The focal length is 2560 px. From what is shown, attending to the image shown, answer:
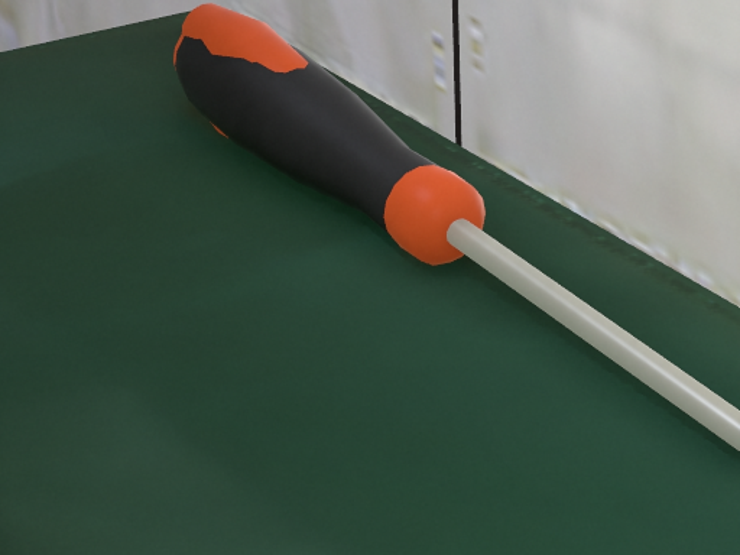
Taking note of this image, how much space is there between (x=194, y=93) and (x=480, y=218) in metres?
0.087

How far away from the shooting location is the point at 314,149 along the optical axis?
0.519m

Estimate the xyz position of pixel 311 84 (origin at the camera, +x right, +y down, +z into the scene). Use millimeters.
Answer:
(-12, -40, 530)

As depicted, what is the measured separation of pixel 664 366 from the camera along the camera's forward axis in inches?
17.51

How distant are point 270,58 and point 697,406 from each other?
14.5 centimetres

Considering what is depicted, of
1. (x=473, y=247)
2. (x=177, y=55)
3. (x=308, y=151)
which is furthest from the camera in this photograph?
(x=177, y=55)

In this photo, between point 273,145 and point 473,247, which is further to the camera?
point 273,145

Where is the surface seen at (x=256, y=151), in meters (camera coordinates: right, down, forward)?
(-0.024, -0.027, 0.538)

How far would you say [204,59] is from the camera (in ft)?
1.809

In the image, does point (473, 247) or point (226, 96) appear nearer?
point (473, 247)

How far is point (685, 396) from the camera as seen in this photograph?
43.8cm

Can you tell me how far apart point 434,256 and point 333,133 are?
0.125ft

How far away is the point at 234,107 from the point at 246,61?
0.010 metres

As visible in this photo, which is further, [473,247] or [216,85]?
[216,85]

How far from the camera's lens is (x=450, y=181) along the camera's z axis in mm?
495

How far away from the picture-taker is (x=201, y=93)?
0.551m

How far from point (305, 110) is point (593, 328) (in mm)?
95

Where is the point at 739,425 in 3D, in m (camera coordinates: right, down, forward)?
(0.062, 0.025, 0.428)

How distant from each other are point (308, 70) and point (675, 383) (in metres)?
0.131

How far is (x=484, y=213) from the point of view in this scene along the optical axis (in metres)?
0.502

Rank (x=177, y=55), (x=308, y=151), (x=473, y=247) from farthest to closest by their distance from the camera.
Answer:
(x=177, y=55) > (x=308, y=151) > (x=473, y=247)

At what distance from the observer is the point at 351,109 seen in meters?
0.522

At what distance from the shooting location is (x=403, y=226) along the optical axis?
1.626 feet
